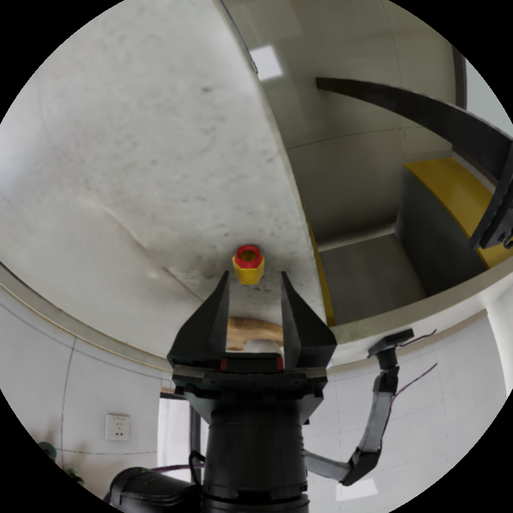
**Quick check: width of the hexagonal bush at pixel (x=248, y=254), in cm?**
2.4 cm.

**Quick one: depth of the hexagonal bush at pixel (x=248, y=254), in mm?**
159 mm.

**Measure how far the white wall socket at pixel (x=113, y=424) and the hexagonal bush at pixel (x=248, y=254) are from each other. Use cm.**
65.8 cm.

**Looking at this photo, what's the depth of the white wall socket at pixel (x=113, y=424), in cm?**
32.0 cm.

